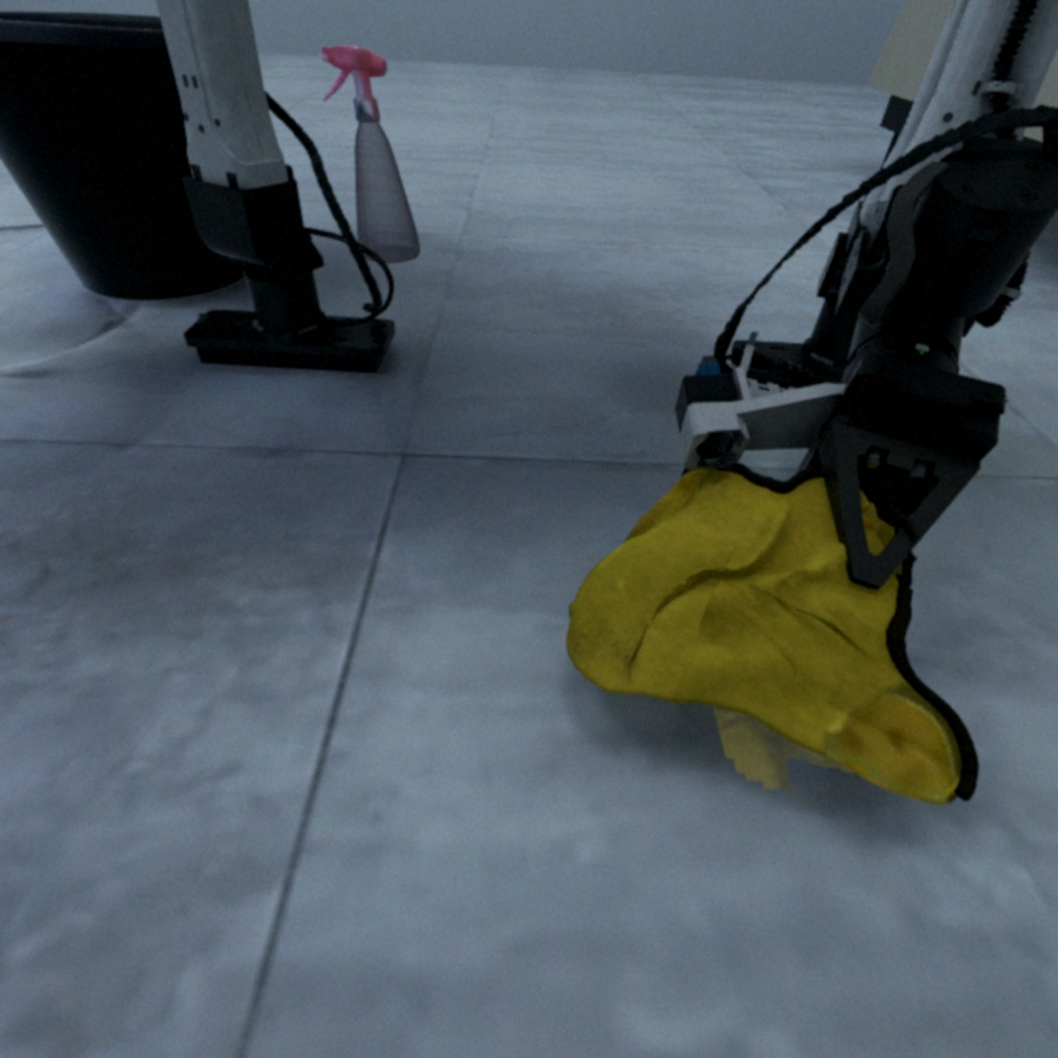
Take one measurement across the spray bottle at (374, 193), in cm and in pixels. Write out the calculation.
Real span ≈ 6.7 cm
Edges: (355, 198), (403, 186)
Span in pixels = √((403 − 355)² + (198 − 186)²) = 49 px
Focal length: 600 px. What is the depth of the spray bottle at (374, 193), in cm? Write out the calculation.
Depth = focal length × real span ÷ span in pixels = 600 × 6.7 ÷ 49 = 82.0 cm
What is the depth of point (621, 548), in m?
0.311
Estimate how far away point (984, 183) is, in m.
0.280
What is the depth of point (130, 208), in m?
0.638
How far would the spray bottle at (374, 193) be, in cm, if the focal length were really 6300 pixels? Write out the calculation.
Depth = focal length × real span ÷ span in pixels = 6300 × 6.7 ÷ 49 = 861.4 cm
